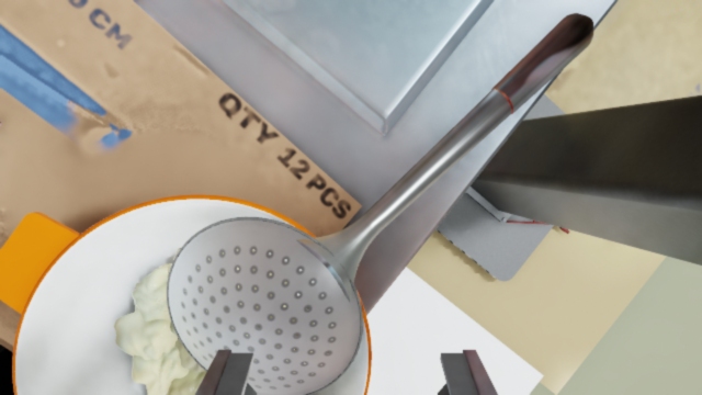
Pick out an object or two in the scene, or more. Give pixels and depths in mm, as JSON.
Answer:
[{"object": "pale lumpy food", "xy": [161, 369], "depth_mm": 311}, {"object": "steel slotted skimmer", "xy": [337, 260], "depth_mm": 267}]

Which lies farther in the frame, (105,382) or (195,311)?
(105,382)

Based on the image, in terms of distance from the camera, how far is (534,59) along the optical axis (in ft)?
1.081

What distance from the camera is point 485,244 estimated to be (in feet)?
3.789

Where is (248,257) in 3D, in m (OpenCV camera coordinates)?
(-0.058, 0.034, 0.265)

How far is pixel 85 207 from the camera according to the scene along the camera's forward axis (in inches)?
12.51

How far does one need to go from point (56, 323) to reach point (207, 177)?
12.6cm

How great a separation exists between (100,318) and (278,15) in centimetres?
23.3

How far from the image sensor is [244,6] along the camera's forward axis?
31.7 cm

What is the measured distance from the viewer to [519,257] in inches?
46.08

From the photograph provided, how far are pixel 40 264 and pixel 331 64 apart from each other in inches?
8.44

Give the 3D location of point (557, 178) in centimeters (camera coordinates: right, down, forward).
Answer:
(31.1, -2.9, 70.6)

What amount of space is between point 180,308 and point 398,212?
0.483 feet

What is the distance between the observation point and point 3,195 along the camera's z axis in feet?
1.018

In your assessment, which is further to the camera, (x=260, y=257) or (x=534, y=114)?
(x=534, y=114)

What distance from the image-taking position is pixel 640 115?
0.634m

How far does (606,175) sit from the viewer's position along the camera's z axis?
60.9cm
